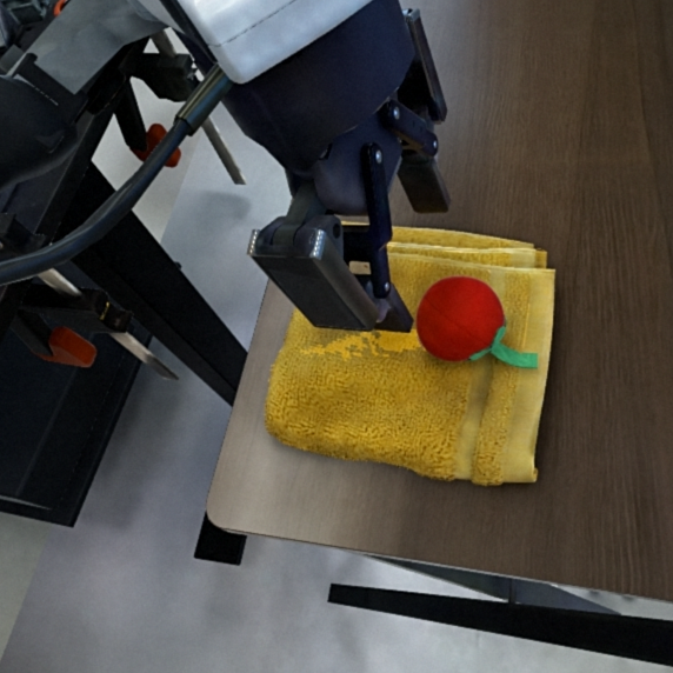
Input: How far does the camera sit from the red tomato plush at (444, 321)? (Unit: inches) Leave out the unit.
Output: 13
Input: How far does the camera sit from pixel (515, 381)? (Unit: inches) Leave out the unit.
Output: 14
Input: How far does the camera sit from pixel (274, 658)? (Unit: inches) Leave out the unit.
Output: 38
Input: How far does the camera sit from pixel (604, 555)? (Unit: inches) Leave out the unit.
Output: 12
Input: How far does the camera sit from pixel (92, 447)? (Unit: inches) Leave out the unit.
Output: 40
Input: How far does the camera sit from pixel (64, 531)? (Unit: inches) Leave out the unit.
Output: 45
